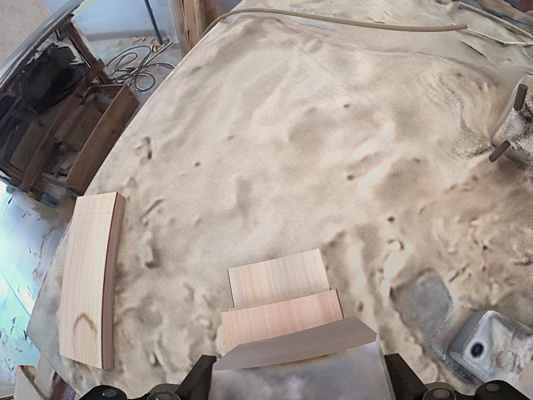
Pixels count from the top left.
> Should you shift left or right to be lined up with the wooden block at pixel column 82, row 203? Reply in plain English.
In this image, the wooden block at pixel column 82, row 203 sits on the gripper's left.
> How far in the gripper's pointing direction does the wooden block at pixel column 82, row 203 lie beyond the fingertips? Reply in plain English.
The gripper's remaining advance to be level with the wooden block at pixel column 82, row 203 is 14.3 centimeters.
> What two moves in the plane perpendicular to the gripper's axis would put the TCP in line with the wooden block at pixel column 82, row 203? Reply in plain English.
To line the gripper up with the wooden block at pixel column 82, row 203 in its own frame, it should move 25.9 centimeters to the left and 8.6 centimeters up.
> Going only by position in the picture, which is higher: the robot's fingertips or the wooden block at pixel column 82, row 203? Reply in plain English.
The wooden block at pixel column 82, row 203 is higher in the picture.
